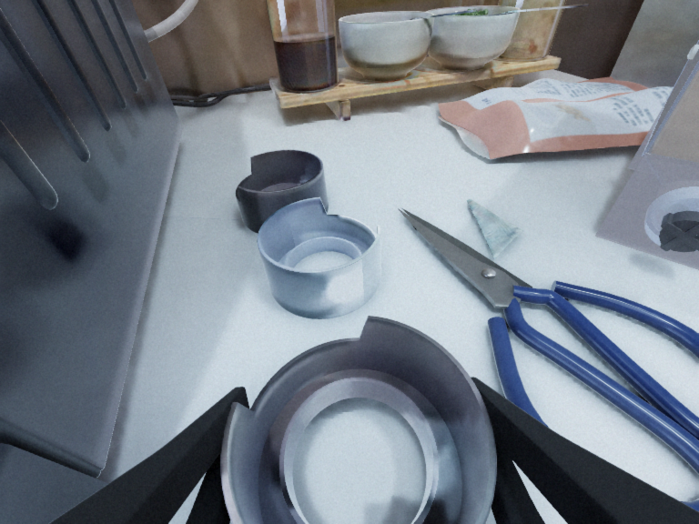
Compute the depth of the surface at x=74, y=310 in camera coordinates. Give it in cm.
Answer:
11.9 centimetres
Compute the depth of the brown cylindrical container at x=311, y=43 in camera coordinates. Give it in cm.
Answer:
34.7 centimetres
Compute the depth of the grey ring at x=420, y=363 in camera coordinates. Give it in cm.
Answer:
11.4 centimetres
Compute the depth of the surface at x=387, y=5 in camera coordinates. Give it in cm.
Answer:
50.8 centimetres
